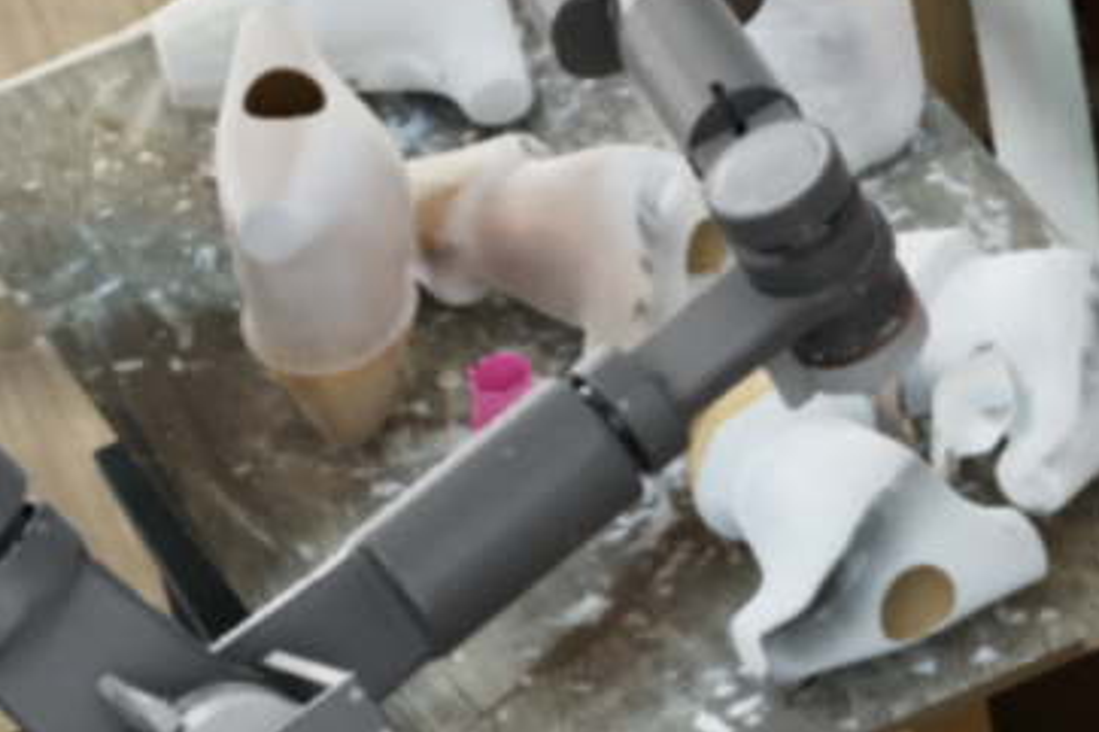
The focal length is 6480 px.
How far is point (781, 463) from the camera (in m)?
2.813
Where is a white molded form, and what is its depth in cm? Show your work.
Location: (332, 256)
Opposite edges: (284, 6), (357, 442)
Apparent span = √((357 − 284)² + (442 − 6)²) = 442 px
Physical span ≈ 20.5 cm
Depth = focal length × physical span ÷ apparent span = 6480 × 20.5 ÷ 442 = 300.5 cm
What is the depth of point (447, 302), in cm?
304.5
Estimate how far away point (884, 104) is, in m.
3.052
